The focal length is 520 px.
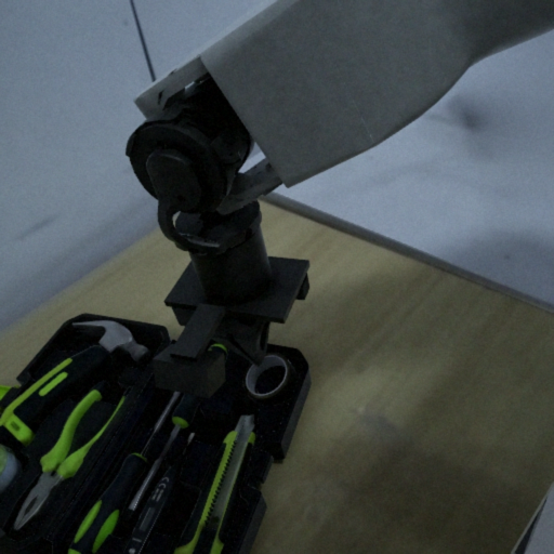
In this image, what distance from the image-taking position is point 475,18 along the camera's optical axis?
10.01 inches

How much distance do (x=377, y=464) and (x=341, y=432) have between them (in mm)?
44

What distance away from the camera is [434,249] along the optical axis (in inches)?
24.91

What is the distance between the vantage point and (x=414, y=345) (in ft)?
1.761

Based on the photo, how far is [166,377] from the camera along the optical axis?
35.2 cm

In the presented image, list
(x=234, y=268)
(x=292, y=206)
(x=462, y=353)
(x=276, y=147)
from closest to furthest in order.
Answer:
(x=276, y=147)
(x=234, y=268)
(x=462, y=353)
(x=292, y=206)

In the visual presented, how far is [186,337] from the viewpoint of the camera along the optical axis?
14.10 inches

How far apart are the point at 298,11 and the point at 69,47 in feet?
1.652

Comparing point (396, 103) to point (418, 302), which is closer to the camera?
point (396, 103)

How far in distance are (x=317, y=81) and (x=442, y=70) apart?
0.211ft

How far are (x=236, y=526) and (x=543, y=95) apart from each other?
83.4cm

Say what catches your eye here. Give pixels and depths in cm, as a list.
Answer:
- green handled screwdriver (181, 412): 48.5 cm
- black voltage tester pen (161, 492): 43.3 cm
- green handled pliers (54, 463): 47.9 cm

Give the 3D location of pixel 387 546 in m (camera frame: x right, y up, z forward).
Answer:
(0.086, -0.208, 0.399)

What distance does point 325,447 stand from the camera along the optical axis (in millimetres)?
470

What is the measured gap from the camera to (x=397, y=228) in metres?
0.675

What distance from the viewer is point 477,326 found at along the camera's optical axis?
54.1cm

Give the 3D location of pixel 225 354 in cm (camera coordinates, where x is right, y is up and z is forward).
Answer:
(-5.4, -8.1, 54.0)

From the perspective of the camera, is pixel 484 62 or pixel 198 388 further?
pixel 484 62
